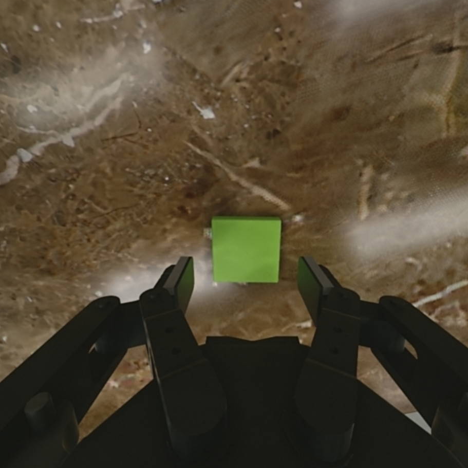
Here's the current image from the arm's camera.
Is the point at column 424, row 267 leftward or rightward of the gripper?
Right.
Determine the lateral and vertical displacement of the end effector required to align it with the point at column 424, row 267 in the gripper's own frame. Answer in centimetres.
13.8 cm right, 1.5 cm down.
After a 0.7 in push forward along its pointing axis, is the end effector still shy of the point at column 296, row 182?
Yes.
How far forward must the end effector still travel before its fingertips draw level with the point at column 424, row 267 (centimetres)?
3.4 cm.
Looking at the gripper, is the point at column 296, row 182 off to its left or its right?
Right.
